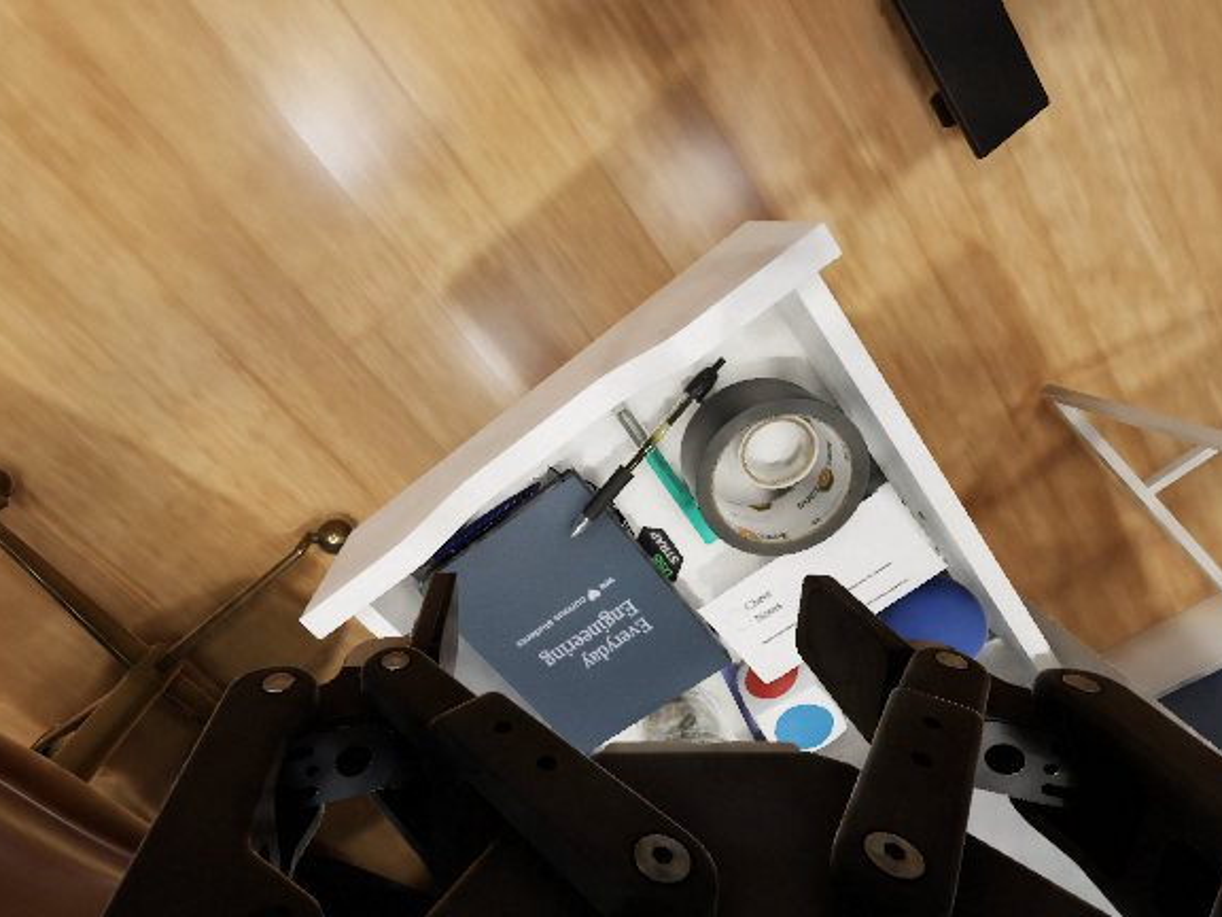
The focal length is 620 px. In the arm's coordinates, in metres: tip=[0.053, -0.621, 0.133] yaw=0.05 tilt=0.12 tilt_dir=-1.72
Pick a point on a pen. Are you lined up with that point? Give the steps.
Pen: at (618, 480)
Spot straight below the gripper: (582, 412)
Gap right in the image ≈ 0.026 m
Gap up in the image ≈ -0.054 m
Image right, in the arm's axes = (cos(yaw), sin(yaw)) = (cos(0.05), sin(0.05)) = (0.999, 0.050)
Image up, in the arm's axes = (-sin(yaw), cos(yaw)) = (-0.050, 0.999)
Move = gap right * image right + gap up * image up = 0.026 * (0.999, 0.050) + (-0.054) * (-0.050, 0.999) = (0.029, -0.053) m
New position = tip + move = (0.053, -0.621) + (0.029, -0.053) = (0.082, -0.674) m
Length of the move = sqrt(0.029^2 + (-0.053)^2) = 0.060 m
Lined up (within 0.02 m)? 0.060 >= 0.02, so no
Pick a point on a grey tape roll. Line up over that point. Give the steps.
Grey tape roll: at (826, 516)
Spot straight below the gripper: (582, 412)
Gap right in the image ≈ 0.149 m
Gap up in the image ≈ -0.069 m
Image right, in the arm's axes = (cos(yaw), sin(yaw)) = (cos(0.05), sin(0.05)) = (0.999, 0.050)
Image up, in the arm's axes = (-sin(yaw), cos(yaw)) = (-0.050, 0.999)
Move = gap right * image right + gap up * image up = 0.149 * (0.999, 0.050) + (-0.069) * (-0.050, 0.999) = (0.152, -0.061) m
New position = tip + move = (0.053, -0.621) + (0.152, -0.061) = (0.205, -0.682) m
Length of the move = sqrt(0.152^2 + (-0.061)^2) = 0.164 m
Lined up already (within 0.02 m)? 0.164 >= 0.02, so no
